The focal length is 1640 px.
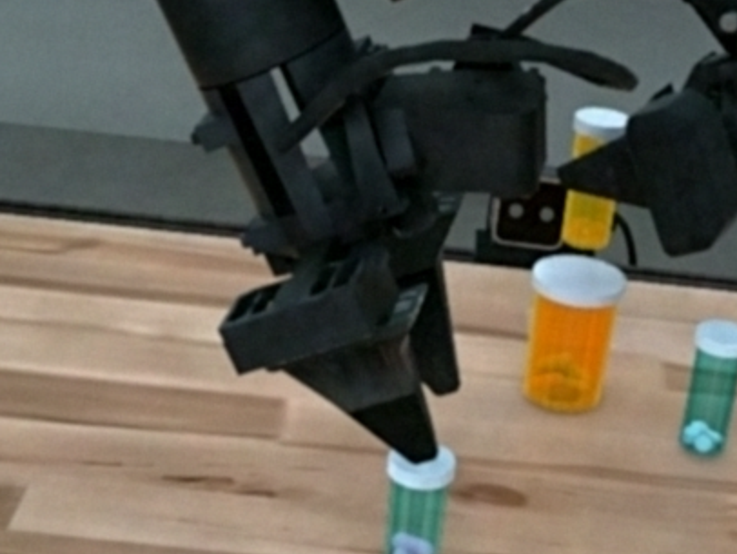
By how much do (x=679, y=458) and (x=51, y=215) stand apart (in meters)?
0.41

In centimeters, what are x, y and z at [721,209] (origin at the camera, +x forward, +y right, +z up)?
(65.2, 14.1, 2.7)

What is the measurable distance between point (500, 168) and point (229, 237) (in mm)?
427

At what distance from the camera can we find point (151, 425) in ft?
2.50

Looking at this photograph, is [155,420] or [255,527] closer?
[255,527]

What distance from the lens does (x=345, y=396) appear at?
586mm

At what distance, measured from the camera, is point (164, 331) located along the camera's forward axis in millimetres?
849

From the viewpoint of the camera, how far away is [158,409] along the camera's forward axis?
77.7 centimetres

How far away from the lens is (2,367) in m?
0.80

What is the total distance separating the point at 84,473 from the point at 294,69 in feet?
0.82

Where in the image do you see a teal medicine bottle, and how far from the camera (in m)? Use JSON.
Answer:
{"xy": [409, 513], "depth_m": 0.635}

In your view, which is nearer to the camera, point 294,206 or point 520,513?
point 294,206

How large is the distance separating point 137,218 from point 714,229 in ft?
1.40

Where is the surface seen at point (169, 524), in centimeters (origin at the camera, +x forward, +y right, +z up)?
(69.3, -8.4, -10.4)

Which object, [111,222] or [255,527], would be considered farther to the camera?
[111,222]

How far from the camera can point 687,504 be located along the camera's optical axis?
738mm

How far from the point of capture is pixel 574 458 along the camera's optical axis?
766 millimetres

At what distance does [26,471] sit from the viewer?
721 mm
